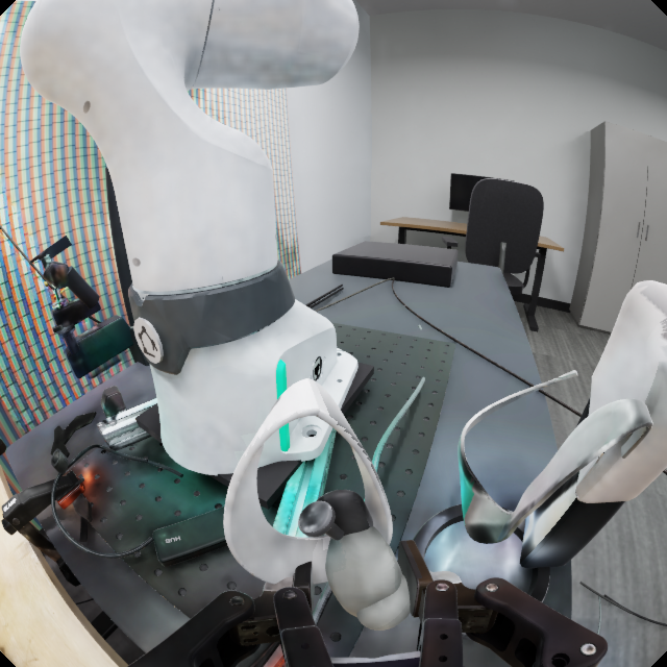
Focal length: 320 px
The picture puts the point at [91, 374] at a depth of 818 millimetres.
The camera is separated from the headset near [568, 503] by 128 millimetres.
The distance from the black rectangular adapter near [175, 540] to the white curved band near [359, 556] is 148 millimetres.
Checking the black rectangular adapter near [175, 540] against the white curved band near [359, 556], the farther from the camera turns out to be the black rectangular adapter.
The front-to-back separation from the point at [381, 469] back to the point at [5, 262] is 255 millimetres.
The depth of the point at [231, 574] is 164 millimetres.
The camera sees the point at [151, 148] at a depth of 129 millimetres.
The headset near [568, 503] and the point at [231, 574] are 217 millimetres apart.
